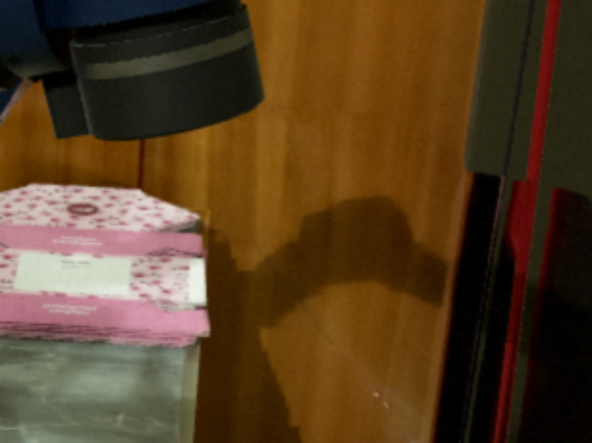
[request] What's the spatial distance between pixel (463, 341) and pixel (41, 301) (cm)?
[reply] 61
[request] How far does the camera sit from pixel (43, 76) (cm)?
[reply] 77
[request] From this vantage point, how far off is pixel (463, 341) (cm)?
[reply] 206
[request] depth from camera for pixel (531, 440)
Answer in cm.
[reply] 211
